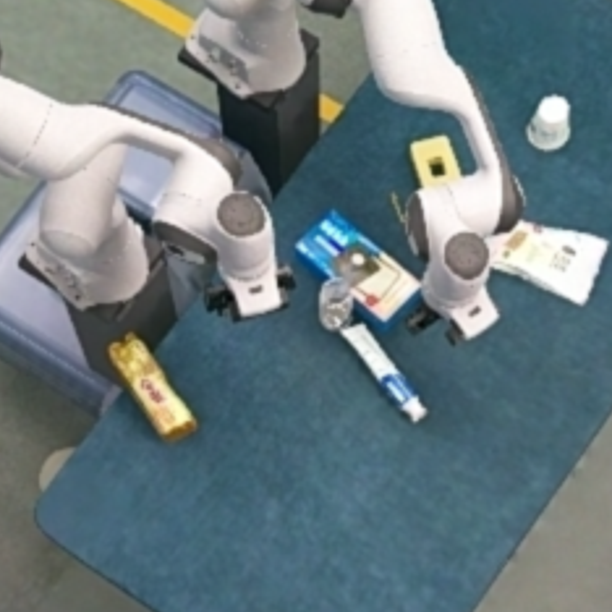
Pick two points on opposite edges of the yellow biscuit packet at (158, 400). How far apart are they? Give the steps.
Physical size ≈ 20.3 cm
Edge pixels: (120, 342), (183, 436)
Apparent size = √((183 - 120)² + (436 - 342)²) = 113 px
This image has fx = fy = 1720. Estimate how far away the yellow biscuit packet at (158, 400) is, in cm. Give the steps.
Depth = focal length × physical size / apparent size = 1720 × 20.3 / 113 = 309.0 cm
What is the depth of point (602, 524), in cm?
367.8
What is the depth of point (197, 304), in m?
3.059
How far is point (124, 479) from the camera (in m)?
2.971
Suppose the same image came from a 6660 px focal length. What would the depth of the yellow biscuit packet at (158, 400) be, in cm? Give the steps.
Depth = focal length × physical size / apparent size = 6660 × 20.3 / 113 = 1196.4 cm
